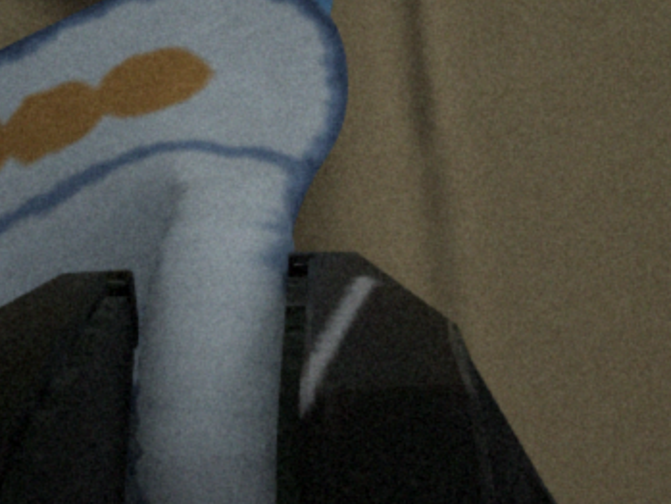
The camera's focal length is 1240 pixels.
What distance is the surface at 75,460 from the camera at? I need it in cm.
6.2 cm.
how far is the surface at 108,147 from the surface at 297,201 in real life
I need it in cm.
2.3 cm.
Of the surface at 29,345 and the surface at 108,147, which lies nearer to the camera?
The surface at 29,345.
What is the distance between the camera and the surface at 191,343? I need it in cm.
7.6 cm.
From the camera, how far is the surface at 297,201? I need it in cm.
9.4 cm.
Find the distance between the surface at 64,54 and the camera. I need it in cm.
12.1 cm.
